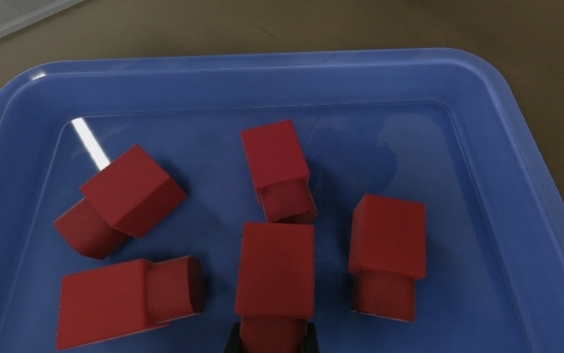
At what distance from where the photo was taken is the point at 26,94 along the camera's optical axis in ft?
0.630

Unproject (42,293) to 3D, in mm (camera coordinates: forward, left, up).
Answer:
(166, 135, -66)

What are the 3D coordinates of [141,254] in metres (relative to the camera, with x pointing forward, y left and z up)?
(0.174, 0.084, -0.047)

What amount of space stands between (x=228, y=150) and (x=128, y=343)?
12.5 cm

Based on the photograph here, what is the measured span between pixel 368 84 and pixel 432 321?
0.156m

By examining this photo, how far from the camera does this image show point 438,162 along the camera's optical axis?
0.641 ft

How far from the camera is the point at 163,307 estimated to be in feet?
0.438

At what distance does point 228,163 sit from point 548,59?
27.9 cm

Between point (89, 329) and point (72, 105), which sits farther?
point (72, 105)

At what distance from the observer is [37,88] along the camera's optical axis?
0.640ft

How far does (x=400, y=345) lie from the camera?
15.2 centimetres

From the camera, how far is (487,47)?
24.4cm

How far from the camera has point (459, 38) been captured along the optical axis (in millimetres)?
249

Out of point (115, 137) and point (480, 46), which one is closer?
point (115, 137)

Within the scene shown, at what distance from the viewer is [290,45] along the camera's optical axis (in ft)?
0.808

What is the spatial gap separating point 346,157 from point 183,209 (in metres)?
0.113

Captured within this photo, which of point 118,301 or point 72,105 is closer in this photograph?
point 118,301
